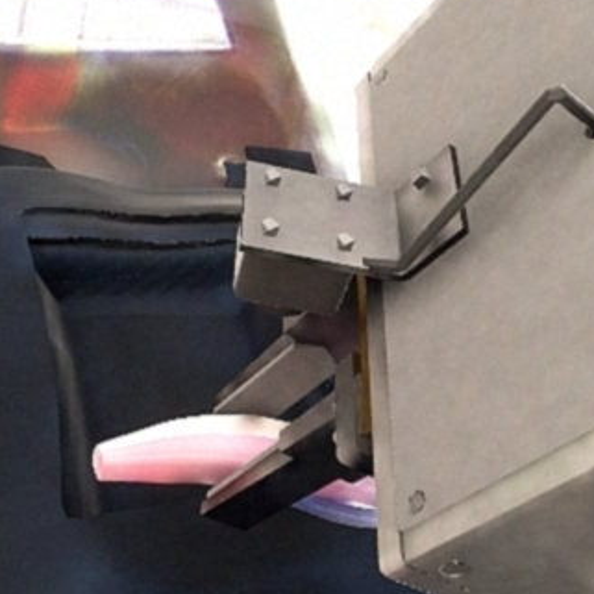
In terms of distance to the camera, between the spot at pixel (x=89, y=191) and the spot at pixel (x=19, y=250) the larger belongs to the spot at pixel (x=89, y=191).
The spot at pixel (x=19, y=250) lies at a distance from the spot at pixel (x=587, y=237) of about 28.3 cm.
The spot at pixel (x=587, y=237) lies at roughly 14.5 cm from the camera.
The photo places the spot at pixel (x=4, y=130) at a depth of 48.1 cm.
Straight-line distance, the spot at pixel (x=385, y=58) to the spot at pixel (x=89, y=191): 22.9 cm.
A string stretched from the spot at pixel (x=408, y=37) to the spot at pixel (x=4, y=130) would measure 31.0 cm.
